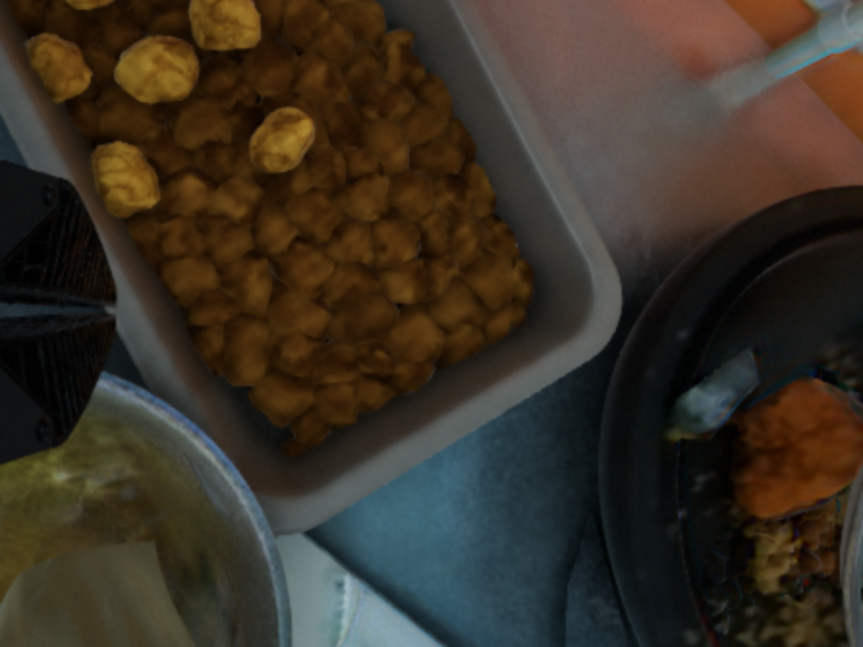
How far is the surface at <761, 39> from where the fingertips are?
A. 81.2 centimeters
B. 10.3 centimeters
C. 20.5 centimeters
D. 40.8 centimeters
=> D.
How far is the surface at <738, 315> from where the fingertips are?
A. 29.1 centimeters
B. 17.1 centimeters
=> A.
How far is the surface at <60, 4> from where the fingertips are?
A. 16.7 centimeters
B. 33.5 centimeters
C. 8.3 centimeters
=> A.
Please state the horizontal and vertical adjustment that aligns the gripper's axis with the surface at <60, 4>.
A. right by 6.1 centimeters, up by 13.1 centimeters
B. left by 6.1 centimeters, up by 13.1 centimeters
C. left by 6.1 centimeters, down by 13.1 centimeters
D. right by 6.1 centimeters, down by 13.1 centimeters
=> B.
